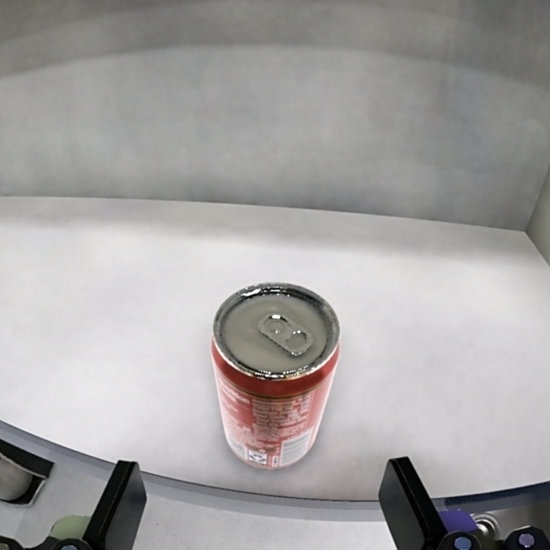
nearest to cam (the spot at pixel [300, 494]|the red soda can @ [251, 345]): red soda can @ [251, 345]
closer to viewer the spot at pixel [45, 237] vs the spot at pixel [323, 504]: spot at pixel [323, 504]
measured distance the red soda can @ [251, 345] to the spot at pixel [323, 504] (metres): 0.13
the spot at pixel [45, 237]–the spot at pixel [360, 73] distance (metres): 0.41
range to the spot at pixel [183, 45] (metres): 0.32
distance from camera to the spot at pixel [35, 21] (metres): 0.29
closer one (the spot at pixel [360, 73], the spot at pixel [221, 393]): spot at pixel [221, 393]
